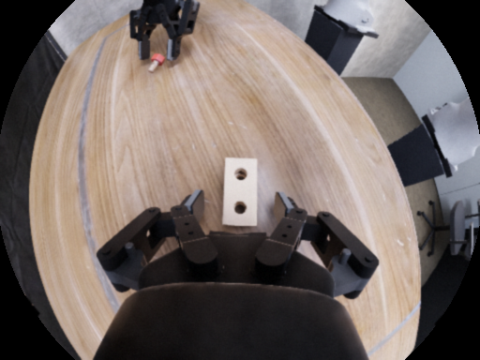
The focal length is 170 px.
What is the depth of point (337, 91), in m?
0.217
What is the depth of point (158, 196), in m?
0.176
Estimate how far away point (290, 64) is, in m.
0.229
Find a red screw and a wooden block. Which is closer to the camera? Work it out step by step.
Red screw: pixel (158, 58), depth ≈ 21.1 cm
Wooden block: pixel (231, 193), depth ≈ 14.8 cm
Depths: 14.8 < 21.1
Closer: wooden block
